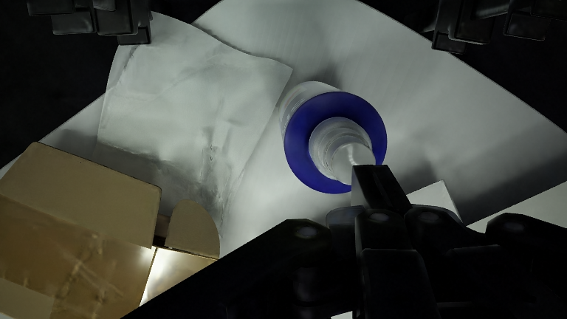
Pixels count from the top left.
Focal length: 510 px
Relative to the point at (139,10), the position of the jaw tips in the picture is lower.
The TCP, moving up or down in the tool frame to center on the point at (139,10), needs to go 4.7 cm up.
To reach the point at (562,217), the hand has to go right.
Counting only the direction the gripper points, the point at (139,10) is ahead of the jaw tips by 15.4 cm.
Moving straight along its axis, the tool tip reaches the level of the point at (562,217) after 15.4 cm.
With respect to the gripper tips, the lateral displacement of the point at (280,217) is 2.3 cm to the left.
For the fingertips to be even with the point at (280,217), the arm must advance 20.2 cm.
